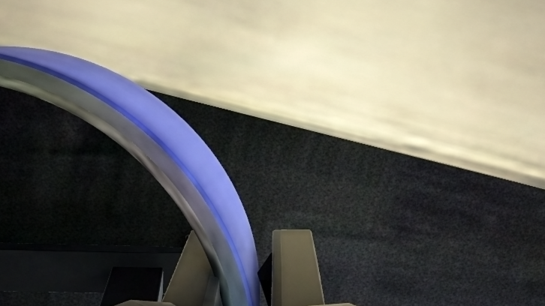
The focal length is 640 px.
Depth to the blue tape roll near (x=184, y=157), please. Give it in centimeters. No need to be exact. Number only.
Answer:
9
Depth to point (x=249, y=87), please. Give it in centimeters. No need to be exact. Number only.
Answer:
18
Depth to point (x=381, y=265), please. Give it in centimeters. No need to be exact. Number only.
Answer:
120
